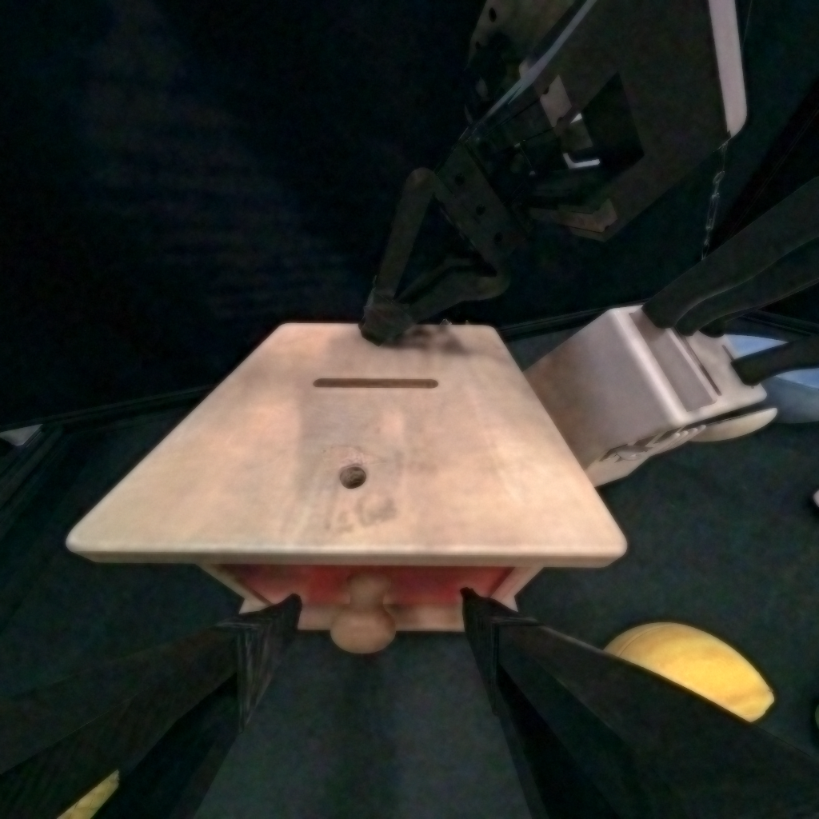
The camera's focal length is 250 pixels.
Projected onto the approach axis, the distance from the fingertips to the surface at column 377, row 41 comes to 0.081 meters.
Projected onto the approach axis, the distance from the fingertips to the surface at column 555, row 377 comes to 0.068 meters.
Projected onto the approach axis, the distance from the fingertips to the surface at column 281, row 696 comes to 0.024 meters.
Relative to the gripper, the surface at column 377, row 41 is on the left.
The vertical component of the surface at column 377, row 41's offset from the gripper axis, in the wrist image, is 0.350 meters up.
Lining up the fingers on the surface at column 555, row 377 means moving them 0.108 meters right and 0.097 meters up.
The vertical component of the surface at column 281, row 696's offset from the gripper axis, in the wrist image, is 0.061 meters down.
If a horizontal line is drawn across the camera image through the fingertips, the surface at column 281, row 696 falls below it.
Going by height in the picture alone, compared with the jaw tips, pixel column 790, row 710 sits lower.
